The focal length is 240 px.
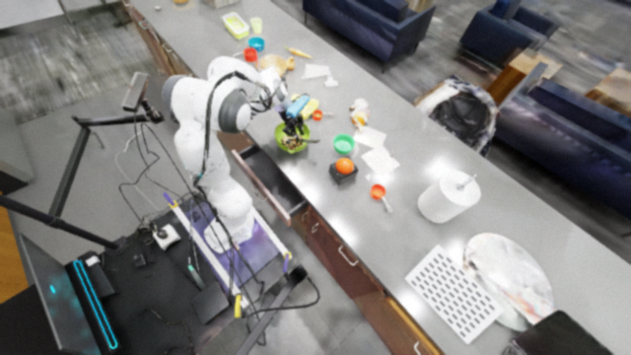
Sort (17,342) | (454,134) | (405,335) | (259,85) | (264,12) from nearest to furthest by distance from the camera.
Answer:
1. (259,85)
2. (17,342)
3. (405,335)
4. (454,134)
5. (264,12)

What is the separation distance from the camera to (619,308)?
0.997m

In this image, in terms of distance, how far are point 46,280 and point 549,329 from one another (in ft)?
5.449

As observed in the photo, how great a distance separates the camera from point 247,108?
584 millimetres

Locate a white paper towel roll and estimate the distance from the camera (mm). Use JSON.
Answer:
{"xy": [437, 195], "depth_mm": 1000}

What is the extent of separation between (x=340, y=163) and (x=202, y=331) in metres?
0.891

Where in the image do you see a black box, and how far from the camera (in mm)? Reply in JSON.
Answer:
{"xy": [341, 170], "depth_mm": 1121}

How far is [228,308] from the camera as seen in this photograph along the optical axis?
952 mm

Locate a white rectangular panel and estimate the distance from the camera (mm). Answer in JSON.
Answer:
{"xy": [478, 311], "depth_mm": 911}

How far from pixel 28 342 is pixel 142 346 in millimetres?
340

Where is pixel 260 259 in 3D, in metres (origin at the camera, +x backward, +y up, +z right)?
(-1.049, -0.365, -0.243)

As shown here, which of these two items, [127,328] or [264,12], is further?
[264,12]

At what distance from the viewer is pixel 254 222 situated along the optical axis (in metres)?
1.134

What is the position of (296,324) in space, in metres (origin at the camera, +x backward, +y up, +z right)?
(-1.652, -1.029, -0.134)

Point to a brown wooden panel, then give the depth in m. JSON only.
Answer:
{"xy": [350, 285], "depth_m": 1.476}

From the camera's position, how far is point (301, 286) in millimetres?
1778

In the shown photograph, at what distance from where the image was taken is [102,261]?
1008mm

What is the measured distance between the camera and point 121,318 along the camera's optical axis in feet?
3.002

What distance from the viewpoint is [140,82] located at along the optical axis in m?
0.851

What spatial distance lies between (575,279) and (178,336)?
1679 millimetres

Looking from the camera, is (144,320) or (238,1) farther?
(238,1)
